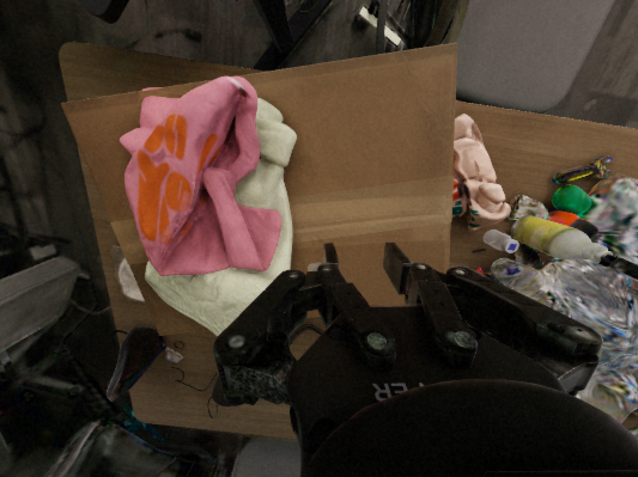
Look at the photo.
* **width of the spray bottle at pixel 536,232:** 6.9 cm
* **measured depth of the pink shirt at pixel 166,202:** 22.8 cm
